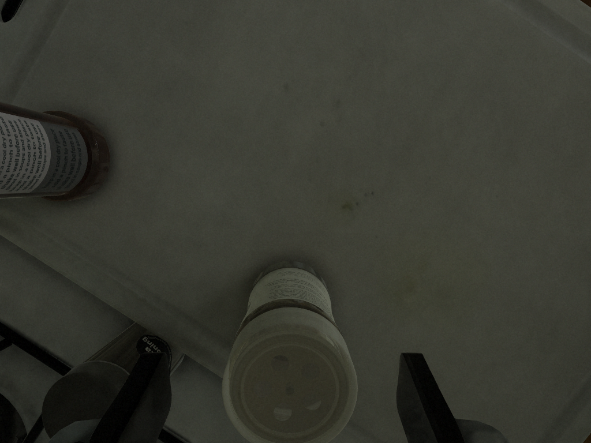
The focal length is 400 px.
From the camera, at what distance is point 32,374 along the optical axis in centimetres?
31.7

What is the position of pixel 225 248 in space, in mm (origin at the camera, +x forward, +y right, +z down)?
(235, -41, 16)

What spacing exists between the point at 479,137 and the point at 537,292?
0.09m

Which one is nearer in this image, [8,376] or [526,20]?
[526,20]

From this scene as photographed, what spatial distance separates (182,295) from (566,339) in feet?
0.73

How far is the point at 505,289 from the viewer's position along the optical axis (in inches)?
9.07

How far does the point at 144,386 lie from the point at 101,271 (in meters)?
0.15

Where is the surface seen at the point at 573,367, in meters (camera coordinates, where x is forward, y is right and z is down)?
(0.233, 0.161, 0.085)

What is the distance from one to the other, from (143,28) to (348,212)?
0.15 meters

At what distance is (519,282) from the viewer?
0.23 m

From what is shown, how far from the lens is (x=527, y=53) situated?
21.7cm

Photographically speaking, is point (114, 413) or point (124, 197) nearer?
point (114, 413)

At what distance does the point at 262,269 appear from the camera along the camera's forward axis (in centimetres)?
23.5

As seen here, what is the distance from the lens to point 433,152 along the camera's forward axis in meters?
0.23

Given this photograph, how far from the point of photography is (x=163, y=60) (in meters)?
0.23

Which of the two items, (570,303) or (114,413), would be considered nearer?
(114,413)

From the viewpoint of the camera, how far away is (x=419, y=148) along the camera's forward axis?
8.84 inches
